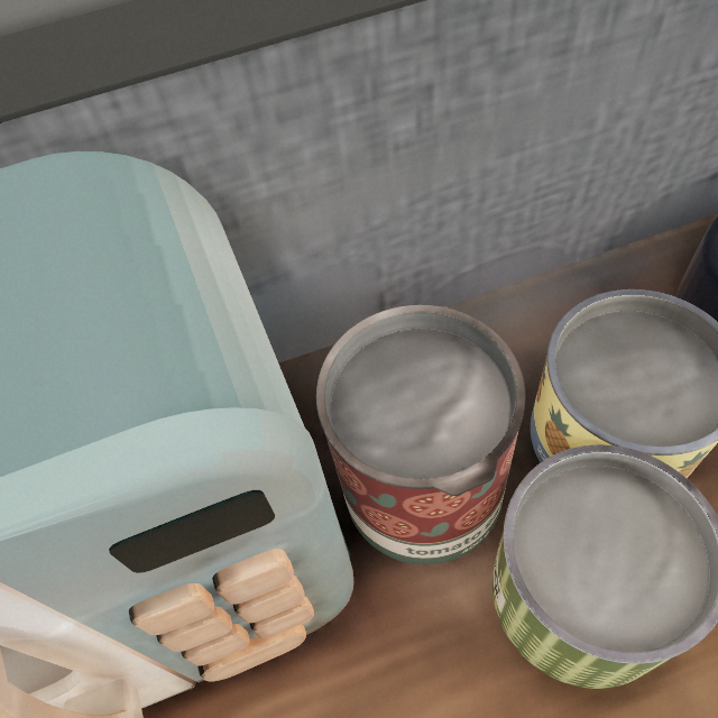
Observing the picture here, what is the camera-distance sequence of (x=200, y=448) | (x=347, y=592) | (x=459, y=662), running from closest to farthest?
(x=200, y=448) < (x=347, y=592) < (x=459, y=662)

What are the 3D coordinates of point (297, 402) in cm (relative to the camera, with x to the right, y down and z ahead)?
(-2.6, 1.8, 29.8)

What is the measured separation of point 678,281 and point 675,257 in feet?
0.045

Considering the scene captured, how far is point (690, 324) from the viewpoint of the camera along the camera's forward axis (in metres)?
0.248

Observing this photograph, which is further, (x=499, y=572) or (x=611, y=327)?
(x=611, y=327)

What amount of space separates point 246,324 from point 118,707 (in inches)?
4.91

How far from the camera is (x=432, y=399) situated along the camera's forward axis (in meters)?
0.216

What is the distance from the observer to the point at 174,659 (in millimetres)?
206

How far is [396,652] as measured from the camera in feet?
0.796

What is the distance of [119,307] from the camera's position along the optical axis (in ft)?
0.459

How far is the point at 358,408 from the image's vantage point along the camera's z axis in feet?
0.712

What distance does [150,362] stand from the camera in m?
0.134

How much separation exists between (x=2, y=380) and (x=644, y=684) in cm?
21.6

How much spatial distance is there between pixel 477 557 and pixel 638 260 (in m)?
0.160

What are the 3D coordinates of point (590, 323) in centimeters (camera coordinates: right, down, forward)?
(8.4, -1.3, 25.5)

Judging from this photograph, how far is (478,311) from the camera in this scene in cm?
31.5

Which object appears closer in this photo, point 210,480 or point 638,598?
point 210,480

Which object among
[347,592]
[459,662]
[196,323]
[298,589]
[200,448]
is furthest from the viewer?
[459,662]

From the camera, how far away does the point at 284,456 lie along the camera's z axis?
0.134 m

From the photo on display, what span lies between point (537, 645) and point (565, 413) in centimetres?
7.3

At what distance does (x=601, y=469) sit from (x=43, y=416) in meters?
0.169

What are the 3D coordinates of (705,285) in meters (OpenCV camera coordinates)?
(0.135, -0.029, 0.274)

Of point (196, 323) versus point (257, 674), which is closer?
point (196, 323)
